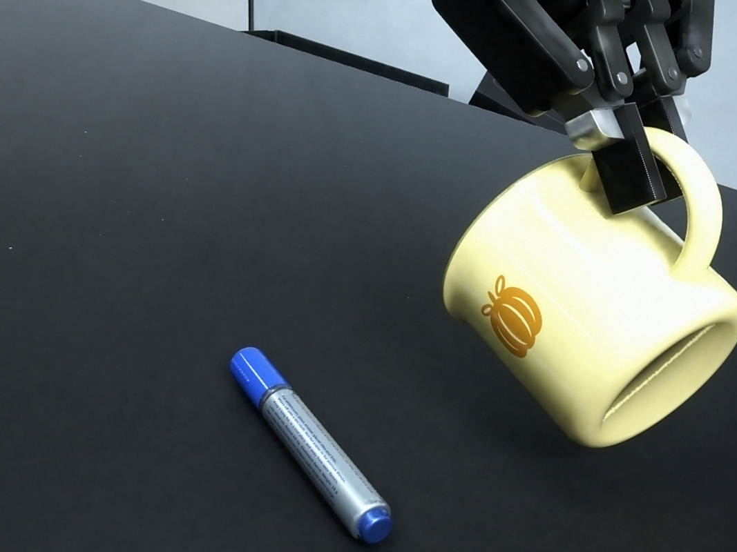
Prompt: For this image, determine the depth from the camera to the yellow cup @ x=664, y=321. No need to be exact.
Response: The yellow cup @ x=664, y=321 sits about 30 centimetres away.

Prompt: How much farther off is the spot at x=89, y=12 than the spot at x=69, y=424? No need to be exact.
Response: Approximately 73 centimetres.

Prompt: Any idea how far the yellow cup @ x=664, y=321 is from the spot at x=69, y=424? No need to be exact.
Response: About 25 centimetres.

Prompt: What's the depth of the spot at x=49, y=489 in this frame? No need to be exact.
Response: Somewhere near 34 centimetres.

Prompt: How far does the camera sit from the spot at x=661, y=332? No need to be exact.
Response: That's 30 centimetres.

